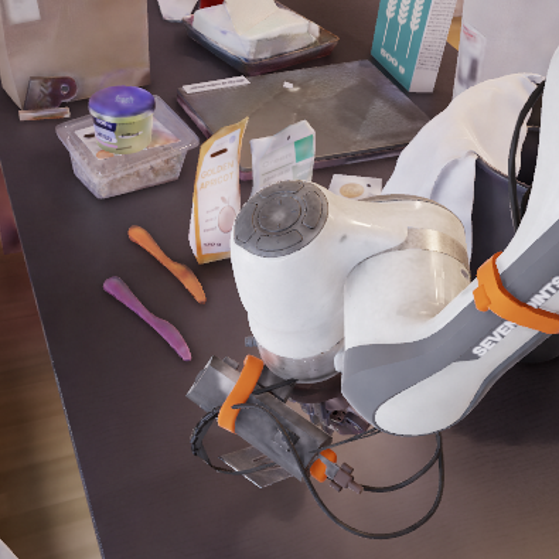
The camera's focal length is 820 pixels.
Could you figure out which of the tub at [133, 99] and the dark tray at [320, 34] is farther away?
dark tray
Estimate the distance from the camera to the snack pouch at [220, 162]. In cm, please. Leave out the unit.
100.0
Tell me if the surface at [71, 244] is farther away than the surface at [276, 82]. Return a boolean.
False
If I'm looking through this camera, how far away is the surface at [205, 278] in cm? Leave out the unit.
108.1
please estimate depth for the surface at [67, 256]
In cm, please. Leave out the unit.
108.9
